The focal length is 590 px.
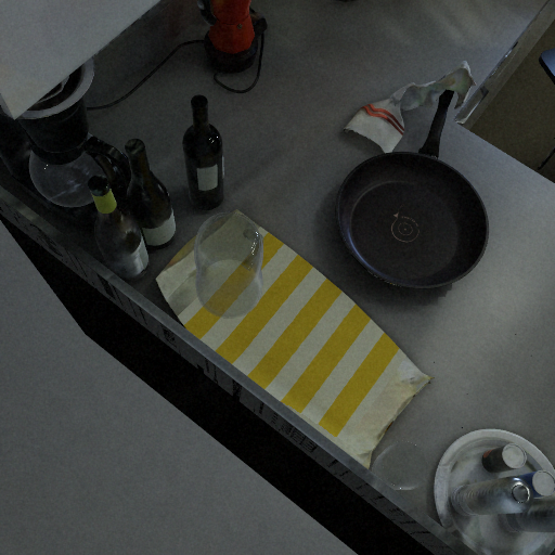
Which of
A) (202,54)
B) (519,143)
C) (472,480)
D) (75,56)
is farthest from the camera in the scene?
(519,143)

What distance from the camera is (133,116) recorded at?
1.316 meters

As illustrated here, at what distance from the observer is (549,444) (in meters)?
1.091

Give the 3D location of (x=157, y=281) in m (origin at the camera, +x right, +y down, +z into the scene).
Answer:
(-0.228, 0.007, 1.134)

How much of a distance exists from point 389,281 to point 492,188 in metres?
0.371

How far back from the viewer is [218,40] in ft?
4.340

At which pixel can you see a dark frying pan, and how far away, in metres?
(401, 218), 1.255 metres

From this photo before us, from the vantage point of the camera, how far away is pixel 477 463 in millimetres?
1068

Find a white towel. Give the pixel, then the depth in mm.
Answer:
(390,124), 1325 mm

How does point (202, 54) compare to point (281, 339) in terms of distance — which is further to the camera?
point (202, 54)

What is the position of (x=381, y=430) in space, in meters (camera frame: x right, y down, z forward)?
(0.187, 0.277, 1.072)

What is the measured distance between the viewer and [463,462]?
1067 millimetres

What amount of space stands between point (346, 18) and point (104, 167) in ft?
2.495

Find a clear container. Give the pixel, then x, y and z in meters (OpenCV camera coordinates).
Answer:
(240, 253), at (-0.060, -0.039, 0.955)

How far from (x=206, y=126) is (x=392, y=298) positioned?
49.2 cm

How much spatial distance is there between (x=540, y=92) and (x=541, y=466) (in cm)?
207.5

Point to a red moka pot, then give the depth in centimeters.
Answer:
(231,30), 129.4 centimeters

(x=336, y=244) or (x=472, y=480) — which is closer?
(x=472, y=480)

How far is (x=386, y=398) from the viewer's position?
3.602 ft

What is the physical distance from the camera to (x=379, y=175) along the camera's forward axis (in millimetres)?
1281

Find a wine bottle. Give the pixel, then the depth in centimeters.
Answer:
(156, 227), 110.5 centimeters

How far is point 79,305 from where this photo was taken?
188.9 cm
